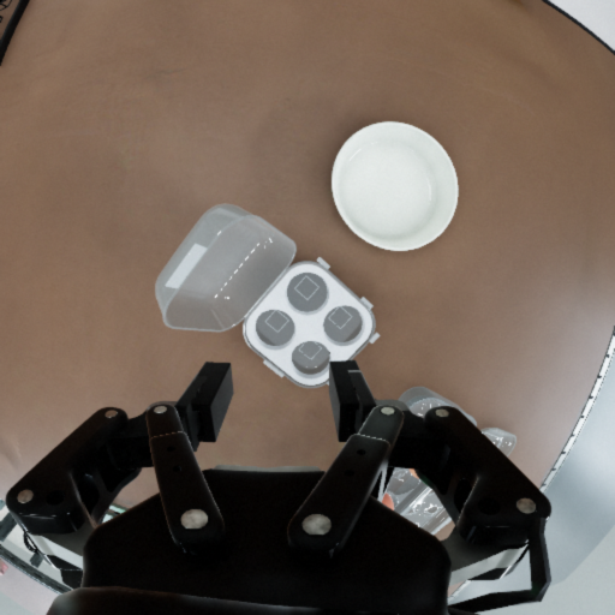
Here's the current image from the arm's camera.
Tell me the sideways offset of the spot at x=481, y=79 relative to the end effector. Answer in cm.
right by 21.9
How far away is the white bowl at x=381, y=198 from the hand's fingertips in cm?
21.2
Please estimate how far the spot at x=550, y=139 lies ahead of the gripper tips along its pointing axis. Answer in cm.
15.4
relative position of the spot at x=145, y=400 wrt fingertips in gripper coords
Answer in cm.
left by 18.1, down by 11.9 and forward by 16.7
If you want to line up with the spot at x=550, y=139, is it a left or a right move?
right
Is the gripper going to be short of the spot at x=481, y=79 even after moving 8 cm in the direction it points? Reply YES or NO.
YES
